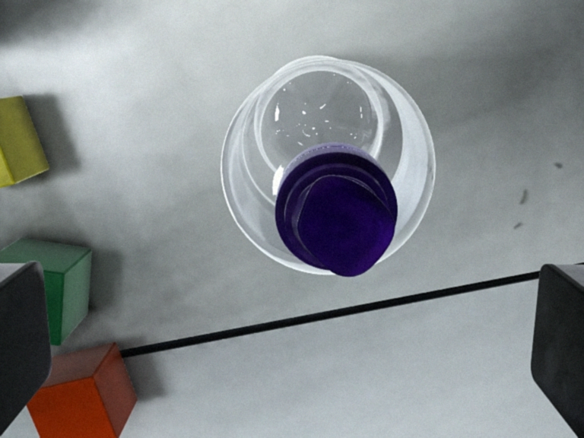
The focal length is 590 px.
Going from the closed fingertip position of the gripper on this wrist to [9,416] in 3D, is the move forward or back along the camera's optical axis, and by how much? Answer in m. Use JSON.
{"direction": "back", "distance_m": 0.026}

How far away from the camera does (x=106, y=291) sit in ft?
1.350

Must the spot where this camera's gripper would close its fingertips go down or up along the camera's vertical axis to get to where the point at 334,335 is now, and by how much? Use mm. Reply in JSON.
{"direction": "down", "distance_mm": 68}

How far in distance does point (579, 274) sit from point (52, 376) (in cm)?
37.2

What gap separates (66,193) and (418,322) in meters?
0.256

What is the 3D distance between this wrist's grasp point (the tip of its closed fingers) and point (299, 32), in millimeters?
279

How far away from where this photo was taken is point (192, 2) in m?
0.359

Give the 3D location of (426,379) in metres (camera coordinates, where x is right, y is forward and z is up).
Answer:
(0.097, 0.424, -0.116)

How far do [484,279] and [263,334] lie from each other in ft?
0.518

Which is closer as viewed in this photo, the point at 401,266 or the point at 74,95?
the point at 74,95

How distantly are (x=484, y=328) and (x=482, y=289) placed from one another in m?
0.029

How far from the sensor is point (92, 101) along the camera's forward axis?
37.7cm

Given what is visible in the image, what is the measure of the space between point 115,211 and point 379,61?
19.9 centimetres

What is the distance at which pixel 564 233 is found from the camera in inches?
15.45

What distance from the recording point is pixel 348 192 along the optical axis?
13.6 cm

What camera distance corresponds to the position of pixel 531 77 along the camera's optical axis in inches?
14.42

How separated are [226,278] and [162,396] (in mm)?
106

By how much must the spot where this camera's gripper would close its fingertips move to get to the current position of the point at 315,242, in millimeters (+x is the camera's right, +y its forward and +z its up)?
(6, 24, 8)

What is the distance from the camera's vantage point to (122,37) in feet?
1.200

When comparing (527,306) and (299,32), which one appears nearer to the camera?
(299,32)

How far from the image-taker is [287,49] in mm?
365

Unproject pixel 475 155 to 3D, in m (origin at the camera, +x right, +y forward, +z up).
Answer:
(0.119, 0.380, 0.041)

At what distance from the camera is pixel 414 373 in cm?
42.3

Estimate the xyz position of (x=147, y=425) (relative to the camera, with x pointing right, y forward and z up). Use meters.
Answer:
(-0.108, 0.439, -0.154)
